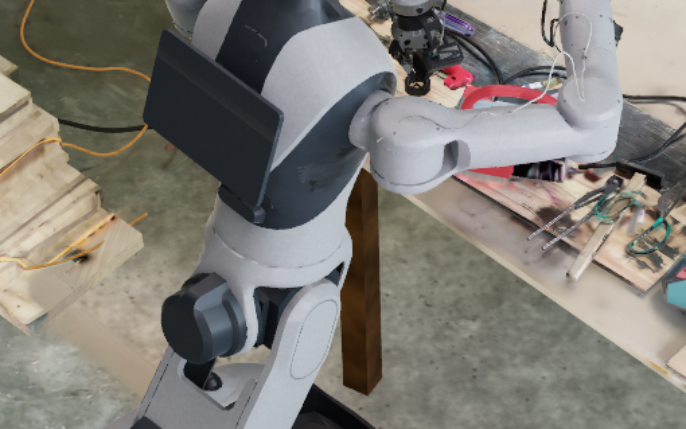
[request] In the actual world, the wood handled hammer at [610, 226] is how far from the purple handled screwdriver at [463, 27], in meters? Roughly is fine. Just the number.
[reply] 0.6
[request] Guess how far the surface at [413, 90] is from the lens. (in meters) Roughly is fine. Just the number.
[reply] 4.3
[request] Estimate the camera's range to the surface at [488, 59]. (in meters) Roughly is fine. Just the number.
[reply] 4.3
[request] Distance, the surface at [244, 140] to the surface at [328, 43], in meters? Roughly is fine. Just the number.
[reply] 0.2
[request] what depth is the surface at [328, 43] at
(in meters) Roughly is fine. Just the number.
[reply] 3.6
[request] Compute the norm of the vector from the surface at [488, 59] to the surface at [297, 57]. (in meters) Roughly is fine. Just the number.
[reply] 0.9
